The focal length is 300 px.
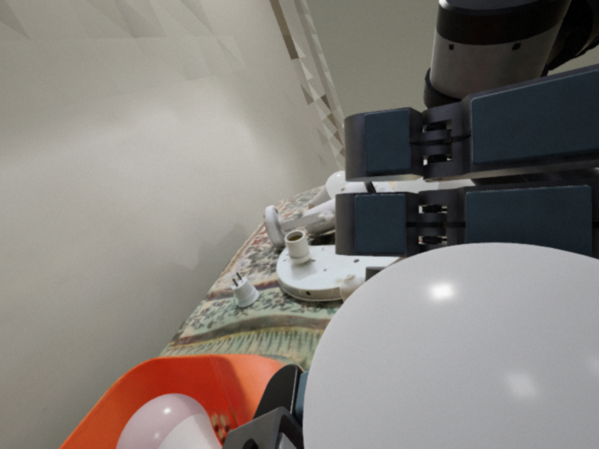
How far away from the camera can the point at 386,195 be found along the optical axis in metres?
0.114

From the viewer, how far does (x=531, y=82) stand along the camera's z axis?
9.7 centimetres

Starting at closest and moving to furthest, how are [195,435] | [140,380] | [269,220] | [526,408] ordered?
[526,408]
[195,435]
[140,380]
[269,220]

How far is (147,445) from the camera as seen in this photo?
0.235 metres

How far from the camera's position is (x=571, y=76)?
0.091 metres

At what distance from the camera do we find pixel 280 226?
0.640 metres

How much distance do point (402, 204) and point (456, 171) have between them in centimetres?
2.3

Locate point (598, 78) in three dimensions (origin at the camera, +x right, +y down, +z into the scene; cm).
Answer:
(8.0, -4.0, 8.8)

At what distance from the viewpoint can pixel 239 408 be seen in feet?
0.696

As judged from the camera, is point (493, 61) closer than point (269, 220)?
Yes

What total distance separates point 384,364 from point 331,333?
20mm

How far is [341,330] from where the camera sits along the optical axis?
6.6 cm

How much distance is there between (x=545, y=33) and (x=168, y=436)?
37.5cm

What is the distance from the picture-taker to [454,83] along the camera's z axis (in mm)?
204

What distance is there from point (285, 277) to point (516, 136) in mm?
461

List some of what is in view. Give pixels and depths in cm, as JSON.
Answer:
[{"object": "white plug adapter", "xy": [242, 285], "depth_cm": 53.1}, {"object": "white spotlight fixture", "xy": [320, 217], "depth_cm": 59.4}]

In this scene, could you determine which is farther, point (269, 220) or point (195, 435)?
point (269, 220)

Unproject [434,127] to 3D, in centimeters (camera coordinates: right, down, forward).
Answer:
(5.1, -3.7, 11.8)
